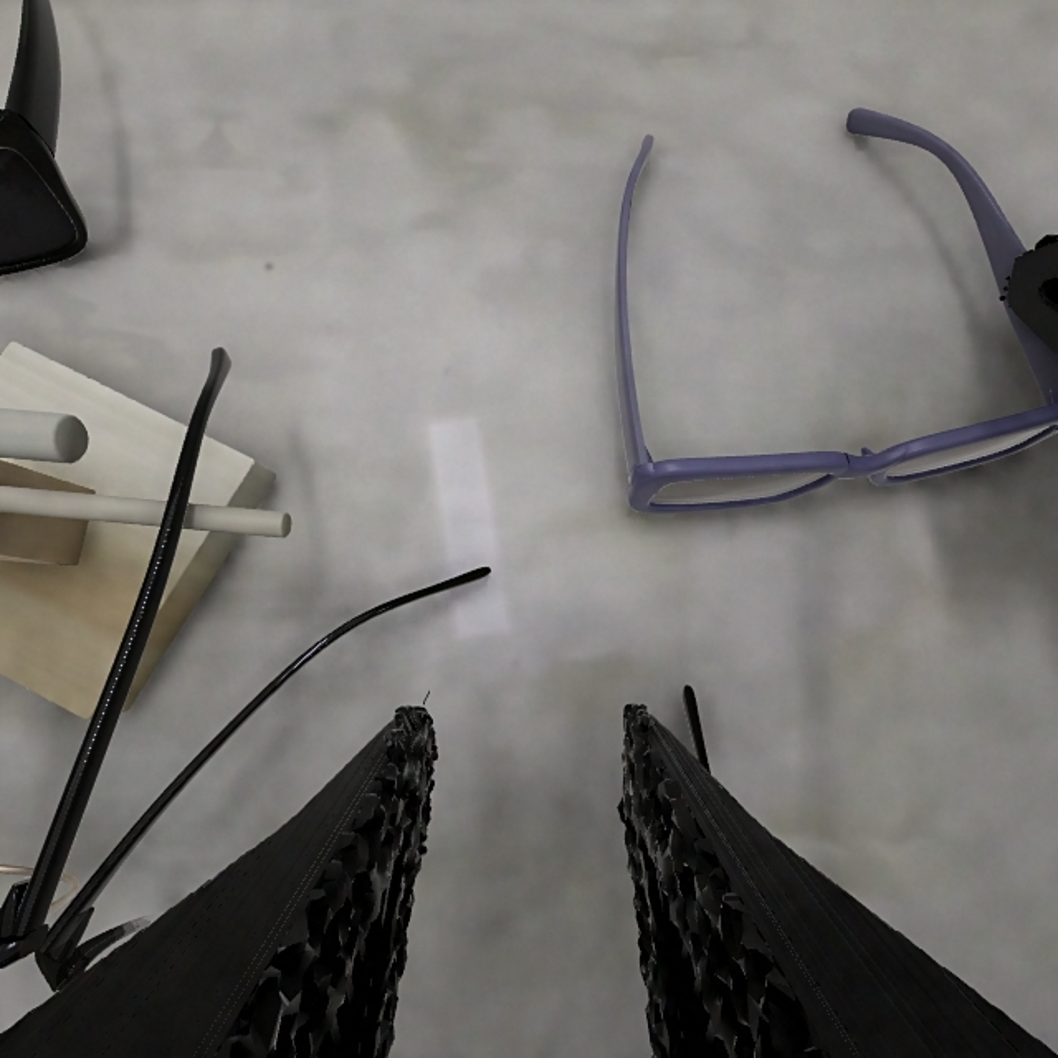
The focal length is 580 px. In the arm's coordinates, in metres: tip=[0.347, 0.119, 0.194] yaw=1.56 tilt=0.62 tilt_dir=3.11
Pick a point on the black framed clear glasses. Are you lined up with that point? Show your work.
Black framed clear glasses: at (63, 944)
Where the gripper would land if lowered straight down: (522, 685)
Offset right in the picture ≈ -0.107 m
Offset up in the picture ≈ -0.056 m
Picture right, in the arm's axes = (cos(yaw), sin(yaw)) = (cos(1.56), sin(1.56)) = (0.011, 1.000)
Picture up, in the arm's axes = (-sin(yaw), cos(yaw)) = (-1.000, 0.011)
Move = offset right × picture right + offset up × picture up = -0.107 × (0.011, 1.000) + (-0.056) × (-1.000, 0.011) = (0.055, -0.108) m
Goal = tip + move = (0.347, 0.119) + (0.055, -0.108) = (0.402, 0.011) m
Length of the move = √(0.055² + (-0.108)²) = 0.121 m
Lined up (within 0.02 m)? 0.121 ≥ 0.02, so no
